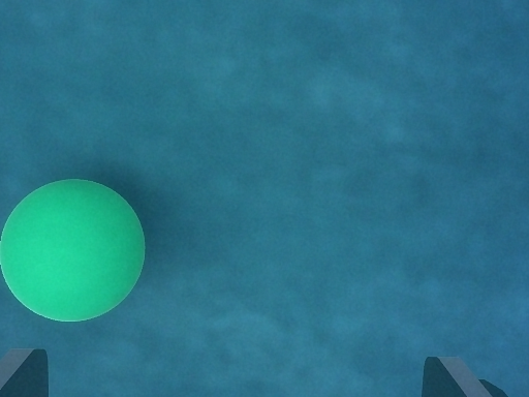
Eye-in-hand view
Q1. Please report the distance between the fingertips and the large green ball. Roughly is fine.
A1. 5 in

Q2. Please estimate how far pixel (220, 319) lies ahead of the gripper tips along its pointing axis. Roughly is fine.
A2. 7 in

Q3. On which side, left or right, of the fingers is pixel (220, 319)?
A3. left

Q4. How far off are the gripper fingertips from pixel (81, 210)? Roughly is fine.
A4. 5 in

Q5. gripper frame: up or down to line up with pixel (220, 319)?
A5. down

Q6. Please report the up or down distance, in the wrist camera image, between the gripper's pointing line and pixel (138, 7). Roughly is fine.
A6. 4 in up

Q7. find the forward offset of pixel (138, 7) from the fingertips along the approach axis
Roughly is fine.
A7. 7 in

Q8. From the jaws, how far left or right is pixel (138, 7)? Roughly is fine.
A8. 2 in to the left

